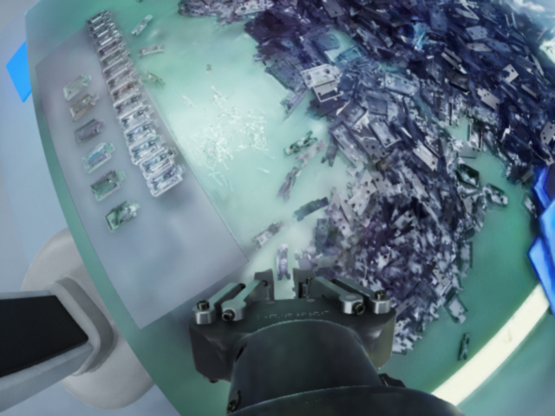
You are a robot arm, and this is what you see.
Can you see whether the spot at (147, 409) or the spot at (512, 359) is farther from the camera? The spot at (147, 409).
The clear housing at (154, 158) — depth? 24.7 cm.
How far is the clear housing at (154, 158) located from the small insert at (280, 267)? 15.3 cm.
